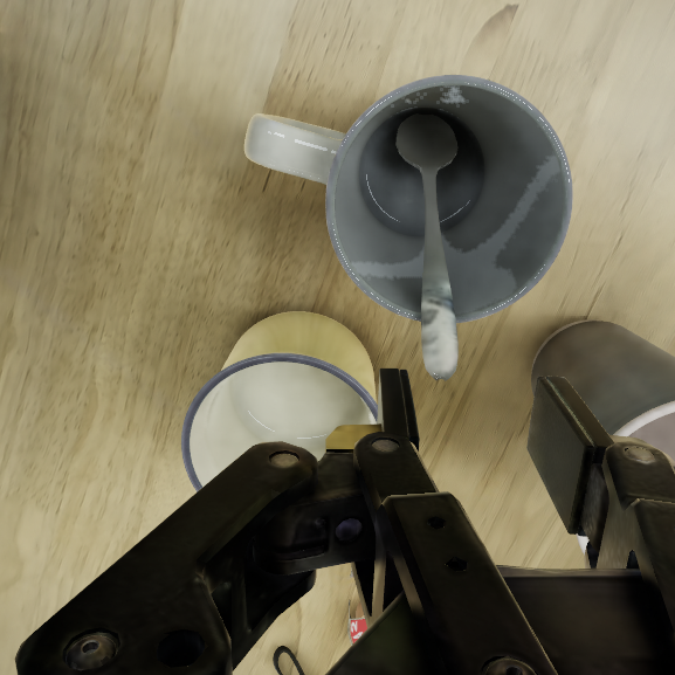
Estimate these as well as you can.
**Question:** Range to the spoon near (432,133)? Roughly is fine.
**Answer:** 32 cm

**Question:** Which of the surface at (88,266) and the surface at (473,530) is at the greater distance from the camera?
**Answer:** the surface at (88,266)

**Question:** Of the two, the surface at (432,641) and the surface at (604,243), which is closest to the camera?
**Answer:** the surface at (432,641)

**Question:** Which one is more distant from the lens: the surface at (349,542) or the surface at (268,61)?
**Answer:** the surface at (268,61)

**Question:** How far is the surface at (268,61) located from the spoon near (432,133)? Roughly is fine.
**Answer:** 9 cm

**Question:** What's the depth of the surface at (646,158) in this frame? Roughly is fine.
**Answer:** 34 cm

